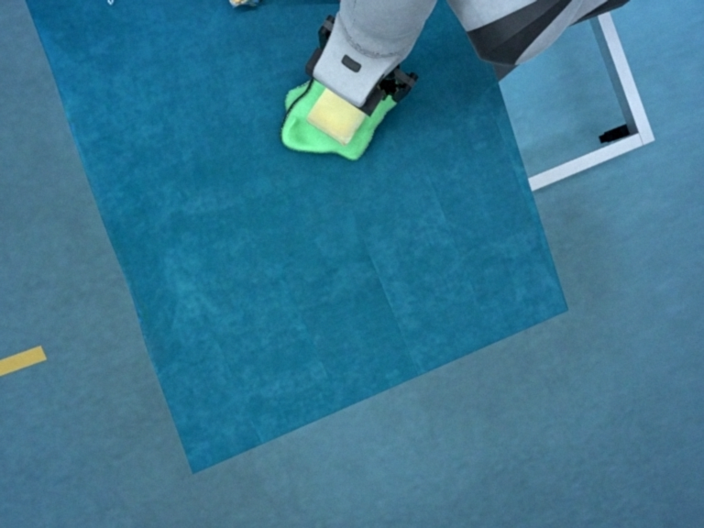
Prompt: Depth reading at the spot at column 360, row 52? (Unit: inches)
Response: 20.0 inches

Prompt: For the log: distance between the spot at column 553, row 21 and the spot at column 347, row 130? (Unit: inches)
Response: 13.2 inches

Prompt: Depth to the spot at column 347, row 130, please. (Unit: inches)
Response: 27.6 inches

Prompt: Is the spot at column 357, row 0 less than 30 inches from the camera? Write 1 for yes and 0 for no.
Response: 1

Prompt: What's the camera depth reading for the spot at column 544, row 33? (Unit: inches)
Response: 16.8 inches

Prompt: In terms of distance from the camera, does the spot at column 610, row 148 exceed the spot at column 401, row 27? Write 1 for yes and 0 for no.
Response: 1

